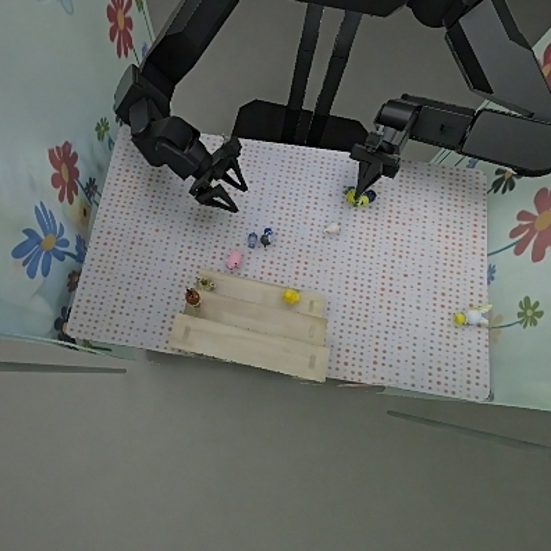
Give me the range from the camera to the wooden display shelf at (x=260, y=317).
69.5 centimetres

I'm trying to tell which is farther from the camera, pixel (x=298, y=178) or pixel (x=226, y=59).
Pixel (x=226, y=59)

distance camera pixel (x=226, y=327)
62.2 centimetres

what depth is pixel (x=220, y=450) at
136.0 centimetres

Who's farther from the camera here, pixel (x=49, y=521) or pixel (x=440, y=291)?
Pixel (x=49, y=521)

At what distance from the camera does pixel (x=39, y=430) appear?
128.8 centimetres

